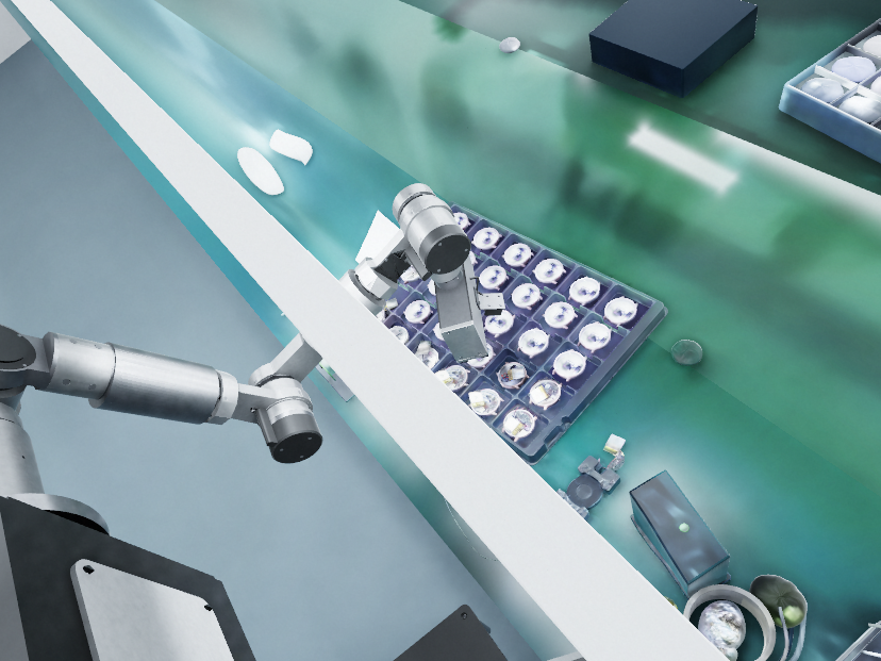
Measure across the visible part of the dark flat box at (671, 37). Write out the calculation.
Actual size: about 23.8 cm
Edge pixels: (605, 19), (733, 55)
Apparent size = sqrt((733 - 605)^2 + (55 - 19)^2) = 133 px
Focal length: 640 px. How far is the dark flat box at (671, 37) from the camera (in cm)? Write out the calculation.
Depth = focal length * actual size / apparent size = 640 * 23.8 / 133 = 114.5 cm
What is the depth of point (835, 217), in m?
0.906
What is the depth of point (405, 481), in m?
0.963
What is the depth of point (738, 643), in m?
0.687
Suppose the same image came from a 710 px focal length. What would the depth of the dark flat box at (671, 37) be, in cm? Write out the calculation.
Depth = focal length * actual size / apparent size = 710 * 23.8 / 133 = 127.1 cm
